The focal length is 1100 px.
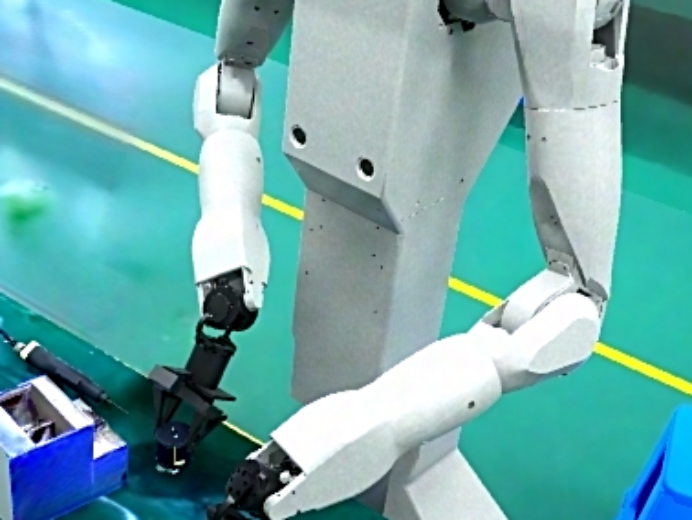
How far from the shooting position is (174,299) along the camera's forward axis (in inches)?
130.50

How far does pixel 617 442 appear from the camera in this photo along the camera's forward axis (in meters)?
2.970

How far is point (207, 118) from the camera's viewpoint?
1801 millimetres

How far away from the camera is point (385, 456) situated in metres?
1.304

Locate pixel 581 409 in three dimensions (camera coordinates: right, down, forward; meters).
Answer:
(0.651, 0.414, 3.076)

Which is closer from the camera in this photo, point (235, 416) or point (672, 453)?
point (672, 453)

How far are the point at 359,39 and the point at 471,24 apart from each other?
0.538 ft

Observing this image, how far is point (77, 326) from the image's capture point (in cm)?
314.0

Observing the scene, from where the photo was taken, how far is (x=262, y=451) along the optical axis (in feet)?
4.290

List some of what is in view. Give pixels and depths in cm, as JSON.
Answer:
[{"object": "black electric screwdriver", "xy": [46, 359], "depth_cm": 181.9}]

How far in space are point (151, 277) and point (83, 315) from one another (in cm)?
29.0

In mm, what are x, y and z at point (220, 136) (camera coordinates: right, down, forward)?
(-201, -198, 1762)

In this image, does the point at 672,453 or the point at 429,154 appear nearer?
the point at 429,154

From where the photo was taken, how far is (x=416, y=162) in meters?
1.475

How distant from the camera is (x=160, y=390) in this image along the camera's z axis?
1611 millimetres

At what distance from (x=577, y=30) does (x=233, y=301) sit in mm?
618

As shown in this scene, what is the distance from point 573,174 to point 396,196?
247 millimetres

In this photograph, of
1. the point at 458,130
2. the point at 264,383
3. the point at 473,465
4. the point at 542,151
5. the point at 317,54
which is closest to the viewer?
the point at 542,151
